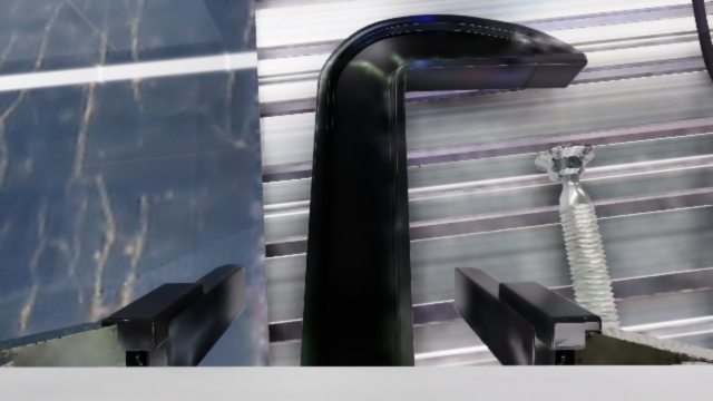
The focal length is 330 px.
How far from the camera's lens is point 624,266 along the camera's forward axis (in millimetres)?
159

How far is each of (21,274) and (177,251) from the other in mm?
75

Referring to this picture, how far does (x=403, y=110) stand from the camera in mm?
163

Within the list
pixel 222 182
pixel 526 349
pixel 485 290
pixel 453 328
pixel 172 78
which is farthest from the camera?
pixel 172 78

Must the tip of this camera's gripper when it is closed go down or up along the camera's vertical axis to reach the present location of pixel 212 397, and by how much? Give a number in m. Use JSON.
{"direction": "up", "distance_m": 0.017}

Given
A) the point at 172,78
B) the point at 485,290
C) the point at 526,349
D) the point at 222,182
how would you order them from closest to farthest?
the point at 526,349 → the point at 485,290 → the point at 222,182 → the point at 172,78

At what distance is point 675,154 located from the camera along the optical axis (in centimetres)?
17.7

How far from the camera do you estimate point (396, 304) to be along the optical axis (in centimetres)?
14.1

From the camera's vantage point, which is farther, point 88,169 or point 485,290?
point 88,169

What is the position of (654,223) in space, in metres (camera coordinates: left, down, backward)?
(-0.151, 0.012, -0.166)

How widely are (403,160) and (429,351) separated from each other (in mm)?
88

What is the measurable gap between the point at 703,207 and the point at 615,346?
6.72 inches

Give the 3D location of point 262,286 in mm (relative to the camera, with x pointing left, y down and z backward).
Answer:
(45, 41, -156)

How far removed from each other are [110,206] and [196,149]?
0.167ft

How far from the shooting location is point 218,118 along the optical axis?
0.603 feet

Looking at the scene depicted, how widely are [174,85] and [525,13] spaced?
0.22 metres

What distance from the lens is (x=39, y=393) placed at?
28mm

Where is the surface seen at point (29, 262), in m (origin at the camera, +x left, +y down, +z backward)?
(0.160, 0.030, -0.160)

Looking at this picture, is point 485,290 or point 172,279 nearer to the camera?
point 485,290

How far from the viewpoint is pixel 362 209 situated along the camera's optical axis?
0.513ft

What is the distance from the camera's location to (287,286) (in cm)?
15.8

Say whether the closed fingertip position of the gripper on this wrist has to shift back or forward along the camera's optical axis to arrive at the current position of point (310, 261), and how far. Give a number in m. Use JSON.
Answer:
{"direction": "forward", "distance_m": 0.022}

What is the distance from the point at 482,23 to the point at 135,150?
7.94 inches

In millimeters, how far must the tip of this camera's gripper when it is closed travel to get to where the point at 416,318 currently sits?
56

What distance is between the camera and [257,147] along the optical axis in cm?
17.8

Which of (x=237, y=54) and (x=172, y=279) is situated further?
(x=237, y=54)

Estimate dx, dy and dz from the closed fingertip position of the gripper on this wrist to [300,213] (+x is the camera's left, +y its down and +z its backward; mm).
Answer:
(26, -27, -45)
